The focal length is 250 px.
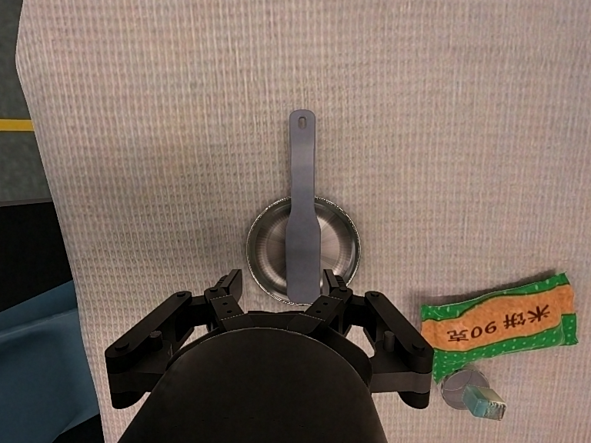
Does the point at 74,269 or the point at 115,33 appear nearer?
the point at 115,33

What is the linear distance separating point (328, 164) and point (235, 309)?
21.4cm

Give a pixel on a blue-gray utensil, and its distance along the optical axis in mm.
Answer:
[302, 285], 280 mm

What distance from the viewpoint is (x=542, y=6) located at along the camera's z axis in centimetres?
26.2

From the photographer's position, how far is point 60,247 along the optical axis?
420 mm

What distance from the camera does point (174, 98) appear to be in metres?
0.281

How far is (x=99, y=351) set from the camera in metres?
0.335

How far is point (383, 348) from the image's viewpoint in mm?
114

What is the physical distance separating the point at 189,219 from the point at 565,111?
451 millimetres

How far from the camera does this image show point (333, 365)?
0.225 ft

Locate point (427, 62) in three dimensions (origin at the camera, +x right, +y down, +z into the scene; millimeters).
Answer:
(145, -175, 273)

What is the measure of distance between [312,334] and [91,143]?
0.337 meters

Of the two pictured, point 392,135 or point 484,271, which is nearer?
point 392,135

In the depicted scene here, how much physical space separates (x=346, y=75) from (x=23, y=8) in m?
0.356

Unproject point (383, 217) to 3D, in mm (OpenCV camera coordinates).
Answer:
(108, -5, 303)

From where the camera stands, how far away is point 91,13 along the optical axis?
267 mm

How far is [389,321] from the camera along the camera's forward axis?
0.124 meters
